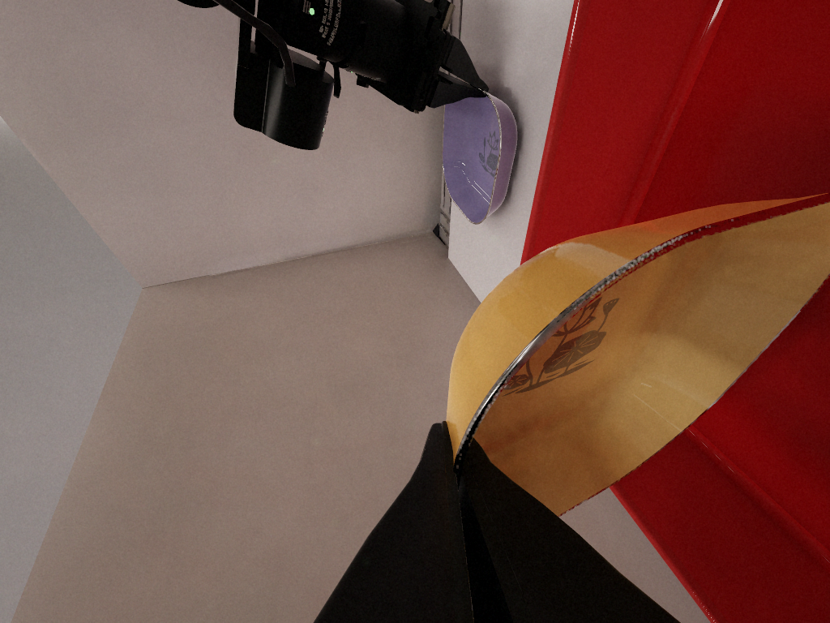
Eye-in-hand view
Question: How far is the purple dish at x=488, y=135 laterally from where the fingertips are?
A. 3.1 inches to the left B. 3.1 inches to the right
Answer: B. 3.1 inches to the right

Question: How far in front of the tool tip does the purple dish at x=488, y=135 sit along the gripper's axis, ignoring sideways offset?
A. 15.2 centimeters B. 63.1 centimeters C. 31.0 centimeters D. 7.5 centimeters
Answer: C. 31.0 centimeters

